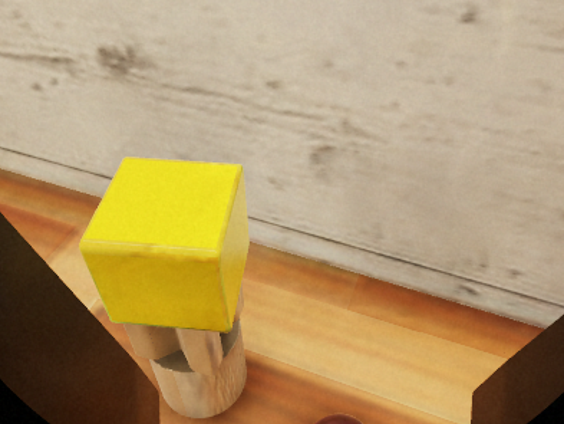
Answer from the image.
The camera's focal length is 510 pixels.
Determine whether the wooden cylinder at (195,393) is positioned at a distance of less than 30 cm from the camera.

yes

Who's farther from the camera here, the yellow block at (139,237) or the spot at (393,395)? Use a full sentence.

Depth comparison of the yellow block at (139,237) and the spot at (393,395): the farther is the spot at (393,395).

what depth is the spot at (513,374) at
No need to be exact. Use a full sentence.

Looking through the camera, the spot at (513,374) is about 8 cm away.

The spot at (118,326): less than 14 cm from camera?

no

